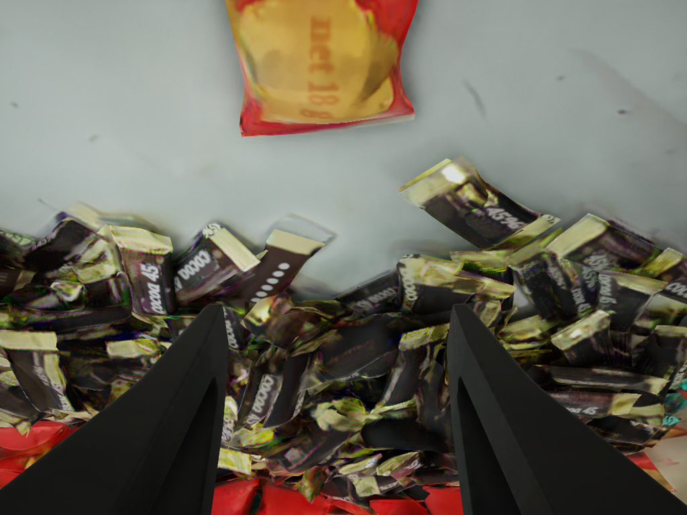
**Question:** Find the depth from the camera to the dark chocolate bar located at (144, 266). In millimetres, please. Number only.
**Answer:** 308

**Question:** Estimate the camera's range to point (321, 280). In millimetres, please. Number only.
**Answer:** 335

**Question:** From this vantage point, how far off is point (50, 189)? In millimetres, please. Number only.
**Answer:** 289

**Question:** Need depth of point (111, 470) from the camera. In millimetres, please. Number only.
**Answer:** 91

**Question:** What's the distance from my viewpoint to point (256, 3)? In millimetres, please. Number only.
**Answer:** 199

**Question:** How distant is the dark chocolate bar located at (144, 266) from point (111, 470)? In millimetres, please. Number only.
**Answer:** 225

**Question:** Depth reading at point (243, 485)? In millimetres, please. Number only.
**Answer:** 517

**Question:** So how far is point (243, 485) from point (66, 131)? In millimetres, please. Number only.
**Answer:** 333

